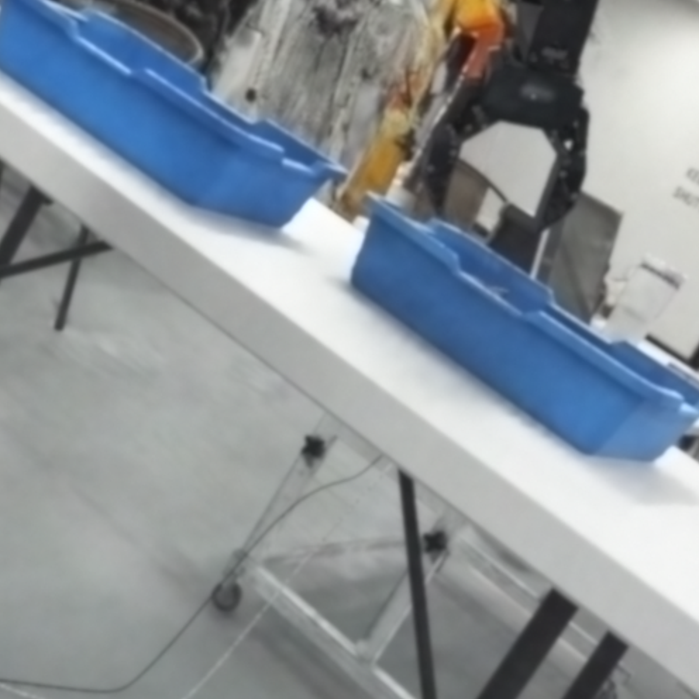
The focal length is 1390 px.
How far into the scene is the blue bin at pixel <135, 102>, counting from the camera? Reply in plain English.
Roughly 1146 mm from the viewpoint.
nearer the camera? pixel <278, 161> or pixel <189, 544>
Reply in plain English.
Should be pixel <278, 161>.
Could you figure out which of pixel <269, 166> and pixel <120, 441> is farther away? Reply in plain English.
I think pixel <120, 441>.
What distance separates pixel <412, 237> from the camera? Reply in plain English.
That's 1180 mm.
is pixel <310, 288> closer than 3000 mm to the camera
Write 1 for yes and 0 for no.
1
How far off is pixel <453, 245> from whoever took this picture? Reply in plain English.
It's roughly 1389 mm from the lens.
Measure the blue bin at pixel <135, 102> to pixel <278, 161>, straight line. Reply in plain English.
Roughly 130 mm in a straight line.
